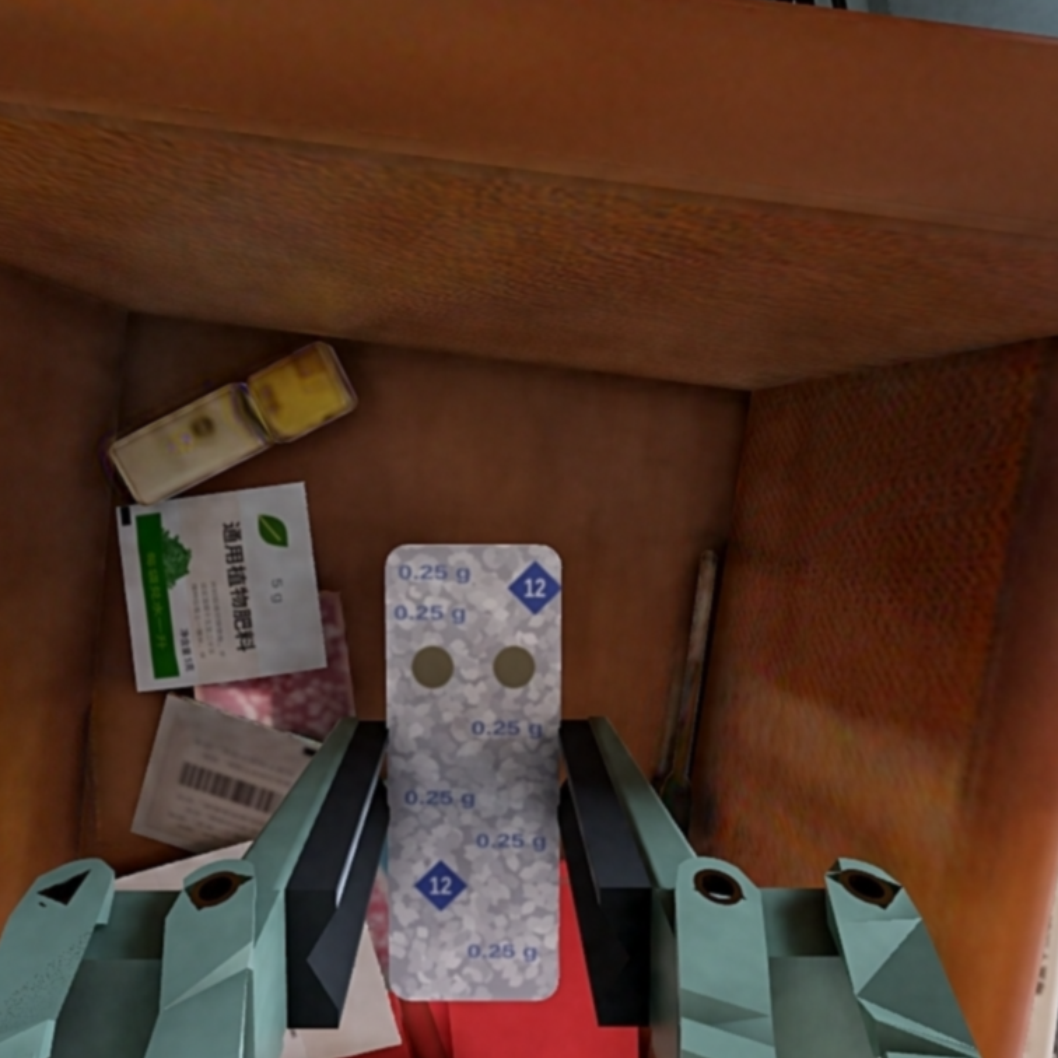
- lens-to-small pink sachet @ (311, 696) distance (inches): 7
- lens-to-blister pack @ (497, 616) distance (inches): 5
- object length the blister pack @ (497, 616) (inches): 4
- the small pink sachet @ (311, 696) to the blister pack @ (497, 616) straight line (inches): 4
